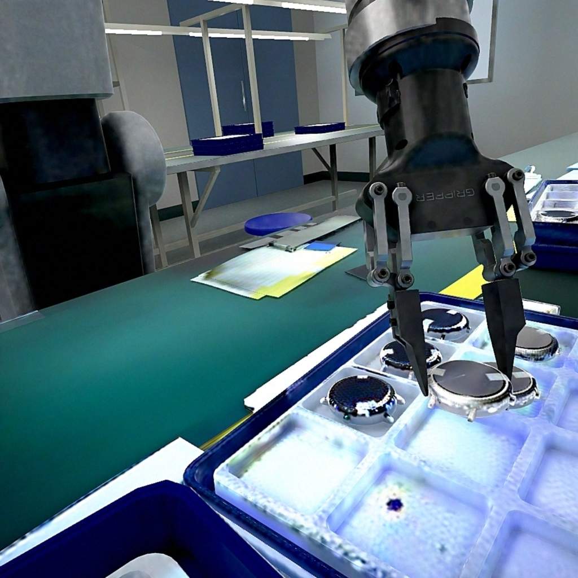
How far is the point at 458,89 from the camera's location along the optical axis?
0.838ft

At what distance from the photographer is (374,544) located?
21.1 cm

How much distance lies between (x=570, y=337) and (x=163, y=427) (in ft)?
1.031

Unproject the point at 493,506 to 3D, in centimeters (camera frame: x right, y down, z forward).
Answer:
(9.5, 10.1, 21.4)

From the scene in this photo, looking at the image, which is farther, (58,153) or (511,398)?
(58,153)

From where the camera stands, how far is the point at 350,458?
26.3 centimetres

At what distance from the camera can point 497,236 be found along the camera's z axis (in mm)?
254

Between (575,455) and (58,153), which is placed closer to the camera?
(575,455)

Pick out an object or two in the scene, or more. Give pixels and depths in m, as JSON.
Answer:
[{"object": "grey flat bar", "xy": [335, 226], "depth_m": 0.792}, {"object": "white paper", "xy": [257, 267], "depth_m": 0.641}]

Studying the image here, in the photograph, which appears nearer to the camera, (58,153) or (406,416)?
(406,416)

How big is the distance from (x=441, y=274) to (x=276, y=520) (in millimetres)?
414

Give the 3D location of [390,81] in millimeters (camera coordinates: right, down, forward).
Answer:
(58, -118, 261)

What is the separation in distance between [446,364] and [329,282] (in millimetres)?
308

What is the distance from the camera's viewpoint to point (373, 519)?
22.4cm

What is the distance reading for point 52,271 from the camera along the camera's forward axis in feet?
1.983

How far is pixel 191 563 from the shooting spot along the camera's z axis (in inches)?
6.36

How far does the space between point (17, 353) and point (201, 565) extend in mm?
391

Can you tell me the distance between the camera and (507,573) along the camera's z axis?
7.62 inches
